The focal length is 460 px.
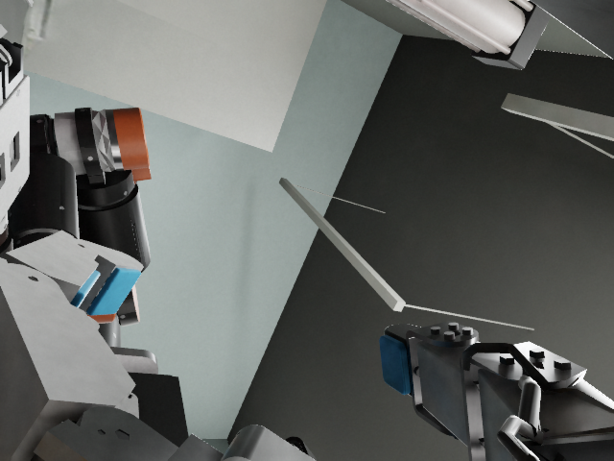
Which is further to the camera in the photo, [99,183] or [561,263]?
[561,263]

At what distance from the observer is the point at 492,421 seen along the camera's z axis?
5.11 inches

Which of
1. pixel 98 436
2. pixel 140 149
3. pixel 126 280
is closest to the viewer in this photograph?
pixel 98 436

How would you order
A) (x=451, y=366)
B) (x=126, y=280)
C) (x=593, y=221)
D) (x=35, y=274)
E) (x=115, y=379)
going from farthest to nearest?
(x=593, y=221) → (x=126, y=280) → (x=451, y=366) → (x=35, y=274) → (x=115, y=379)

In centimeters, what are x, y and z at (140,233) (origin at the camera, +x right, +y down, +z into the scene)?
(-26.9, 0.5, 73.9)

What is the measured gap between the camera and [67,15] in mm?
1439

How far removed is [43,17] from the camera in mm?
1418

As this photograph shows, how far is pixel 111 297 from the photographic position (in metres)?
0.19

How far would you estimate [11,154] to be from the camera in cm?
35.8

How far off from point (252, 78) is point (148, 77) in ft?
1.23

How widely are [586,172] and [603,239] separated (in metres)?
0.28

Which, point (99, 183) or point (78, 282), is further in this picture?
point (99, 183)

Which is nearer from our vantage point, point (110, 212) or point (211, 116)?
point (110, 212)

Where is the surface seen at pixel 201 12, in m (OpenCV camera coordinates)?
(-0.362, -0.751, 1.574)

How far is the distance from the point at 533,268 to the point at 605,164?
0.46 metres

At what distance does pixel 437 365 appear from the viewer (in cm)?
16.2

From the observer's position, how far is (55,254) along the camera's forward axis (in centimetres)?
15.0

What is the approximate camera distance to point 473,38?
49.2cm

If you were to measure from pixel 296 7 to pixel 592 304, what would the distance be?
59.36 inches

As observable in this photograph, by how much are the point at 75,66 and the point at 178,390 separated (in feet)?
4.37

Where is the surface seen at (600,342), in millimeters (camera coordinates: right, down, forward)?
(1005, 383, 1567)

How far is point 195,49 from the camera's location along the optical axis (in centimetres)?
161.0

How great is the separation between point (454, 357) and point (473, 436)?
0.03 metres
